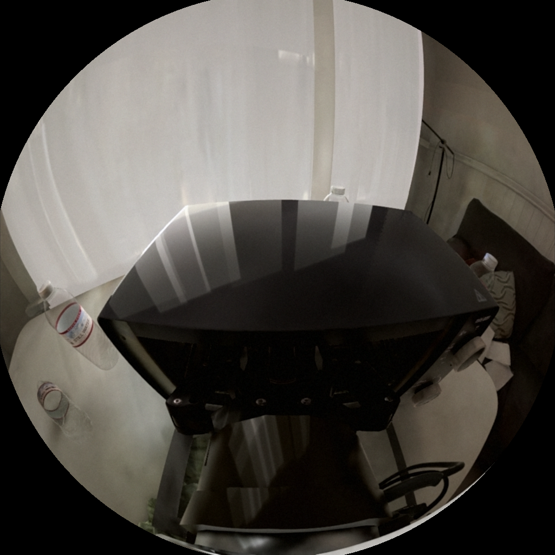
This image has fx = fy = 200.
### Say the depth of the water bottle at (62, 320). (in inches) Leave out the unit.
6

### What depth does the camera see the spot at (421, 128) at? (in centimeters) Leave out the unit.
81

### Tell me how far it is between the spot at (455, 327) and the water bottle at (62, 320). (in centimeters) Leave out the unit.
45

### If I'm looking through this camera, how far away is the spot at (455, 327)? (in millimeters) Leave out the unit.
115

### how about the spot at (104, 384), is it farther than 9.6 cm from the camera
yes

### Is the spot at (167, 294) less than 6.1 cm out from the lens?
no

